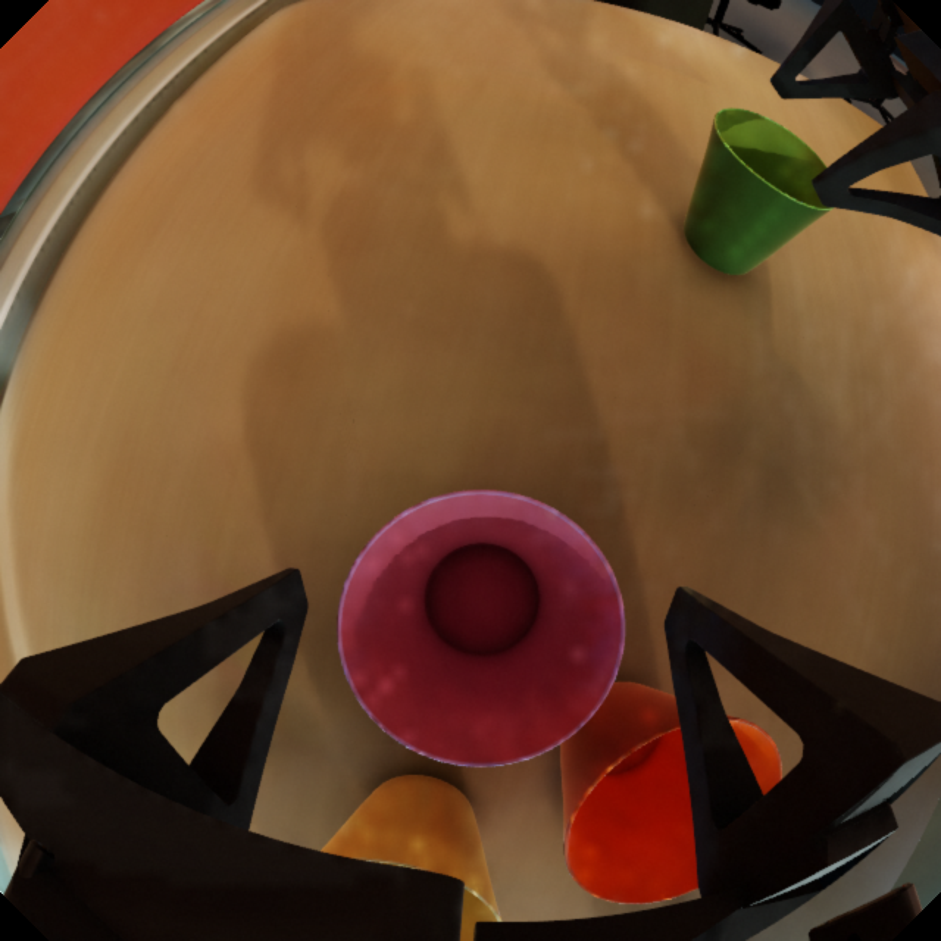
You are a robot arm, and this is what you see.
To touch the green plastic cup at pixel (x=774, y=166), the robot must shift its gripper 16.5cm right, 16.7cm up and 15.2cm forward.
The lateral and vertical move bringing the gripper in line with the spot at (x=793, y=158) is 17.0cm right and 17.2cm up.
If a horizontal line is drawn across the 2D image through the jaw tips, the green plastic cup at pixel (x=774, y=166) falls above it.
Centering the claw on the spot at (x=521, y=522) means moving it 0.9cm right and 0.5cm up.
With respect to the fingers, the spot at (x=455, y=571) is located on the left.
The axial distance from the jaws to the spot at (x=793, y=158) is 13.9cm.
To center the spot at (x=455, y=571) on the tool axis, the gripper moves 1.5cm left and 4.3cm down.
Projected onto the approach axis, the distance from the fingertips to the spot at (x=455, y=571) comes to 6.7cm.
